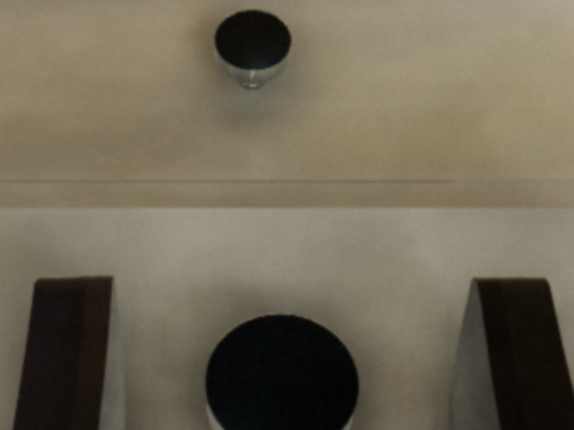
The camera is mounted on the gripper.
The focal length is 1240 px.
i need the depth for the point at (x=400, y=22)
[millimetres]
257
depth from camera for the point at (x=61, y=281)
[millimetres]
113
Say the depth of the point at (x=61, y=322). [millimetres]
110
